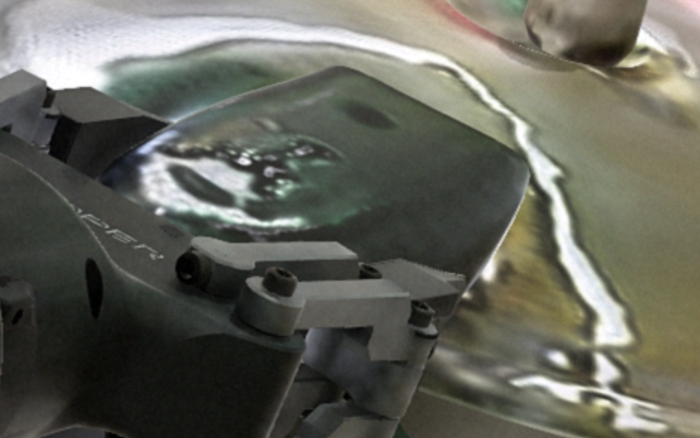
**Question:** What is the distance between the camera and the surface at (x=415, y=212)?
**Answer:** ~77.9 cm

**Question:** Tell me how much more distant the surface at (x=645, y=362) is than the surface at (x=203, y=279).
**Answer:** ~12.3 cm

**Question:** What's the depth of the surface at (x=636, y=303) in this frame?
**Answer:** ~81.6 cm

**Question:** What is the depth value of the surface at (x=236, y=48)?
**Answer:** ~85.6 cm

